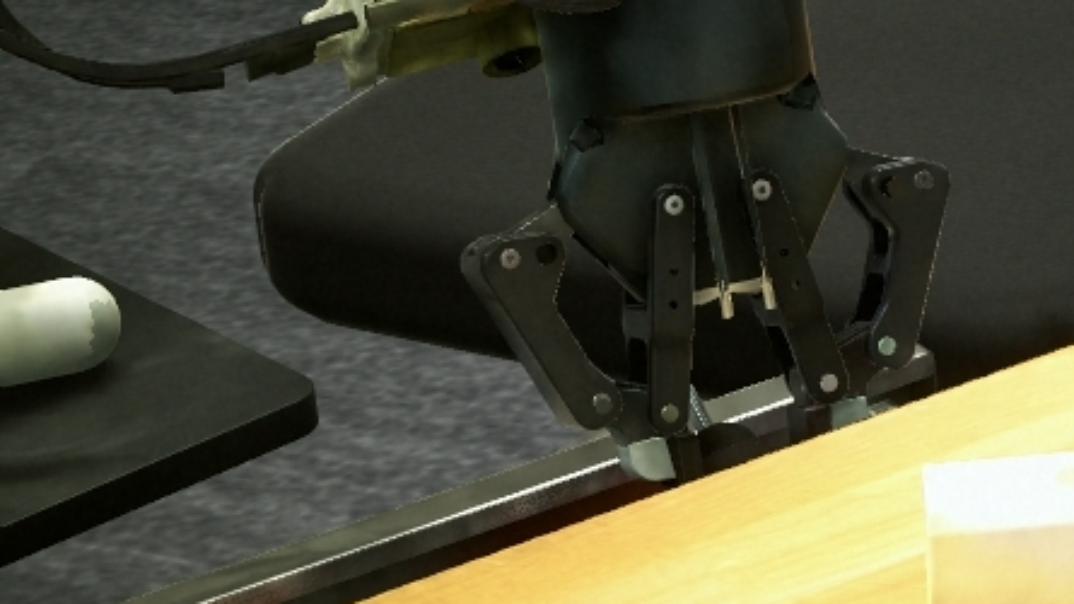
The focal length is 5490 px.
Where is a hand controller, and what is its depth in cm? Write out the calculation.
Position in the image: (34, 324)
Endpoints: (47, 283), (65, 374)
Apparent span = √((65 − 47)² + (374 − 283)²) = 93 px
True span ≈ 3.1 cm
Distance from the camera = focal length × true span ÷ apparent span = 5490 × 3.1 ÷ 93 = 183.0 cm
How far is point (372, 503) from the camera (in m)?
3.463
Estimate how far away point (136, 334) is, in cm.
188.9
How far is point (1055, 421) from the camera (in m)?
1.462
